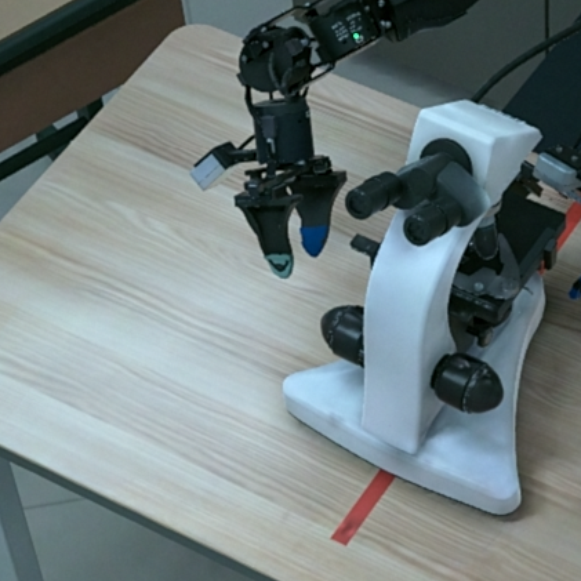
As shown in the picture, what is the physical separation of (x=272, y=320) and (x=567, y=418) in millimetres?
330

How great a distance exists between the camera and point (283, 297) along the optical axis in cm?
265.2

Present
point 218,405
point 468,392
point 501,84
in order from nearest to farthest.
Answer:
point 468,392
point 218,405
point 501,84

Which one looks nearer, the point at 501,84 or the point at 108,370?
the point at 108,370

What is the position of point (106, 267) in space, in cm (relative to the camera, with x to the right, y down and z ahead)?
(-19.5, -2.5, 270.0)

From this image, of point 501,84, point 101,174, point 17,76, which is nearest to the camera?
point 101,174

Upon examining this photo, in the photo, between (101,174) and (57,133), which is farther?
(57,133)

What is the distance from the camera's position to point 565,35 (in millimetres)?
2753

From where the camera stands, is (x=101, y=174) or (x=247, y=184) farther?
(x=101, y=174)

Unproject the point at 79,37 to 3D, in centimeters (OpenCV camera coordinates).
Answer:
(-25.0, -29.9, 300.7)

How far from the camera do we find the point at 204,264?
2691 mm

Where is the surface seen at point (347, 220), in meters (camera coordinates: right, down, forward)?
(0.061, -0.075, 2.714)

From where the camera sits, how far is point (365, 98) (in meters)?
2.828

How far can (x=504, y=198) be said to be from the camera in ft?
8.077

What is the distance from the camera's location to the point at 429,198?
7.520ft

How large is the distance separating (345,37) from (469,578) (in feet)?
1.760

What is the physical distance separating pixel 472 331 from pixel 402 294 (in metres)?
0.150

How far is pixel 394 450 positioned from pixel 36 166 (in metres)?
1.470

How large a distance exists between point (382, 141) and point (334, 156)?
5.6 centimetres

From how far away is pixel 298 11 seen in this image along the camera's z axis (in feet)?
8.161

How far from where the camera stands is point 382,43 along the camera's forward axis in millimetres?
3802

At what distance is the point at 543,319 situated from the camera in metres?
2.603

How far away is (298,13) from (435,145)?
0.261 m
